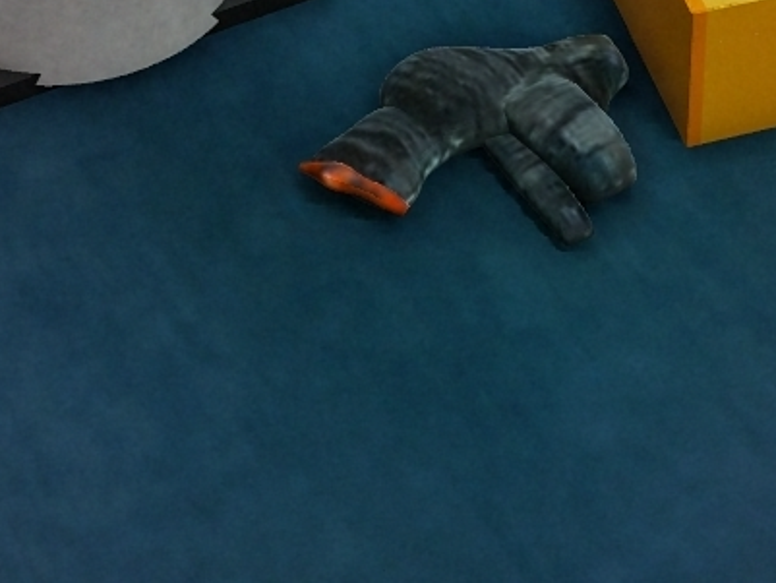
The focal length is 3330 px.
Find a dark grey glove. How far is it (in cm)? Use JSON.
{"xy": [459, 105], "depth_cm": 123.6}
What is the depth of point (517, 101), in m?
1.234
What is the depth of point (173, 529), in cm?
113.1
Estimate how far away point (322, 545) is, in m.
1.126
